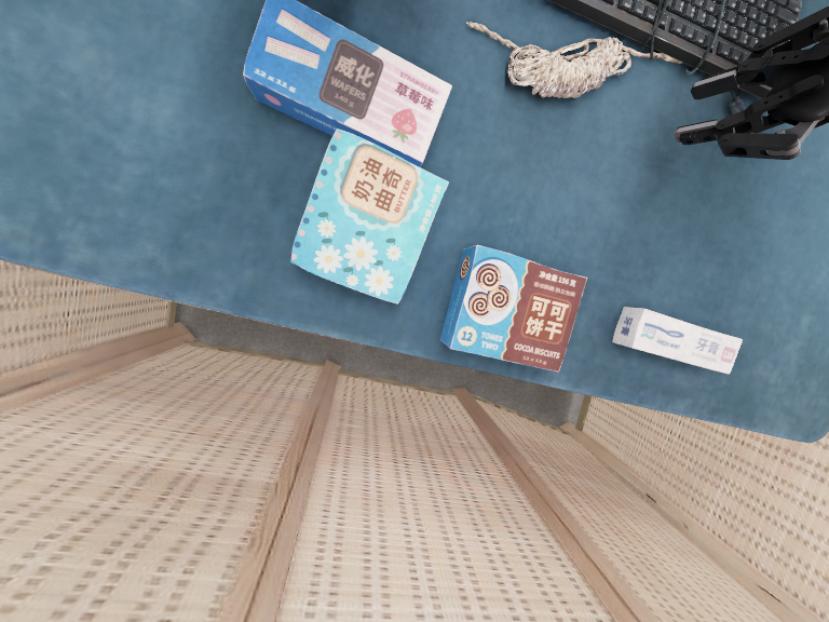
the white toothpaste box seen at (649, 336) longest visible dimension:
197 mm.
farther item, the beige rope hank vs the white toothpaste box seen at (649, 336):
The white toothpaste box.
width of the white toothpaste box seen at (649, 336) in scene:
60 mm.
